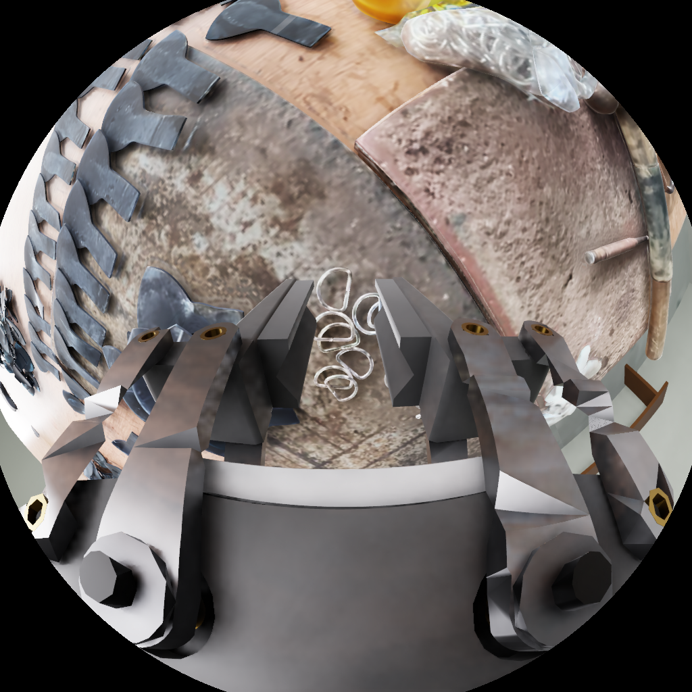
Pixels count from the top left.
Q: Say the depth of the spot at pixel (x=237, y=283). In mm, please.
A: 127
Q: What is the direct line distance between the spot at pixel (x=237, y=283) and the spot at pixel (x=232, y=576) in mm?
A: 135
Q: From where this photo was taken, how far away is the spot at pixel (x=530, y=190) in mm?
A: 95
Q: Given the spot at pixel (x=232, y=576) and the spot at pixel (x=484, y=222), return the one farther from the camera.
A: spot at pixel (x=484, y=222)
